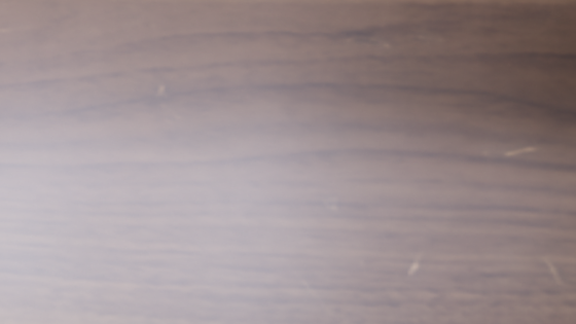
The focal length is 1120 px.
Please report the distance between the lens and pixel 208,320. Tell me briefly. Answer: Pixel 208,320 sits about 13.6 inches away.
How far is pixel 563,179 away from pixel 427,242? Tell me briefly. Answer: The distance is about 1.7 inches.
Where along the depth axis is pixel 157,304, counting from the camera? Tell me briefly. Answer: Somewhere near 13.7 inches.
